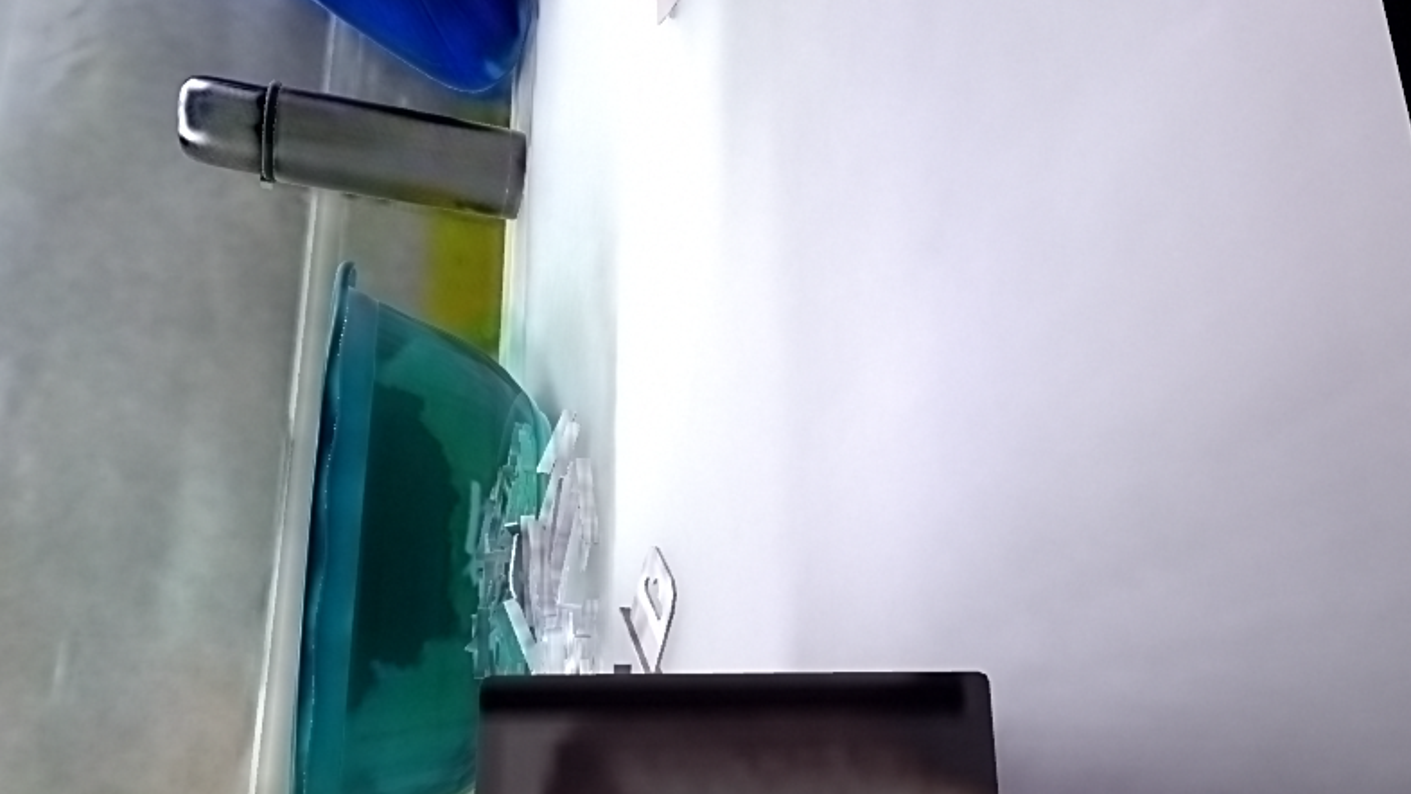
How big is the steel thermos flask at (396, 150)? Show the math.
True size ≈ 18.0 cm
Opposite edges: (264, 133), (525, 168)
Apparent size = √((525 - 264)² + (168 - 133)²) = 263 px
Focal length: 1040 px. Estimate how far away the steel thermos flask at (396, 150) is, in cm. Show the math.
Distance = focal length × true size / apparent size = 1040 × 18.0 / 263 = 71.2 cm
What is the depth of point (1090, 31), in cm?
16.1
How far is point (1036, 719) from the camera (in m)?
0.16
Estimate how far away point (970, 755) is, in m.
0.10
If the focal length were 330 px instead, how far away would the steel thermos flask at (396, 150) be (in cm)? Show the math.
Distance = focal length × true size / apparent size = 330 × 18.0 / 263 = 22.6 cm
